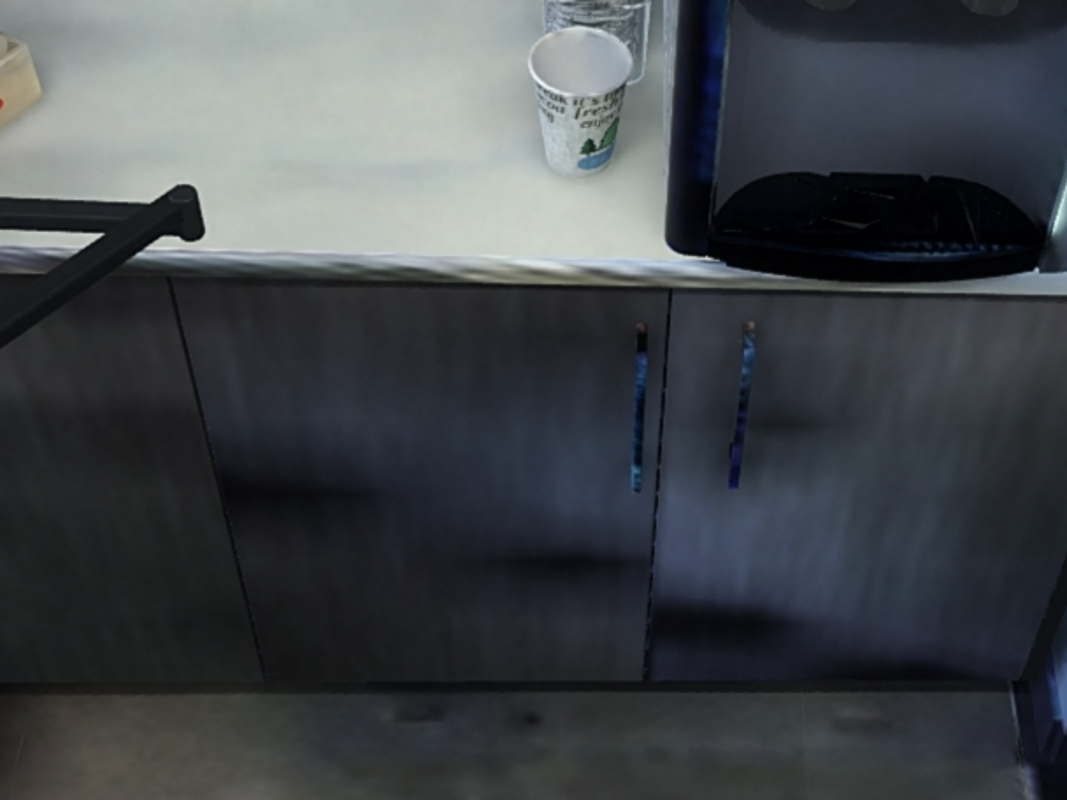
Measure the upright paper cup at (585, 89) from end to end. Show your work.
Real span ≈ 13.3 cm
Edge pixels: (573, 26), (602, 171)
Apparent span = sqrt((602 - 573)^2 + (171 - 26)^2) = 148 px
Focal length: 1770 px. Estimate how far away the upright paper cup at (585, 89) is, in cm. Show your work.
Depth = focal length * real span / apparent span = 1770 * 13.3 / 148 = 159.1 cm
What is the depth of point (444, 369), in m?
1.636
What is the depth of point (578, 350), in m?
1.626
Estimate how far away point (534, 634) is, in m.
1.986
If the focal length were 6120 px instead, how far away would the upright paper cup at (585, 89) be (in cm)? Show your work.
Depth = focal length * real span / apparent span = 6120 * 13.3 / 148 = 550.0 cm
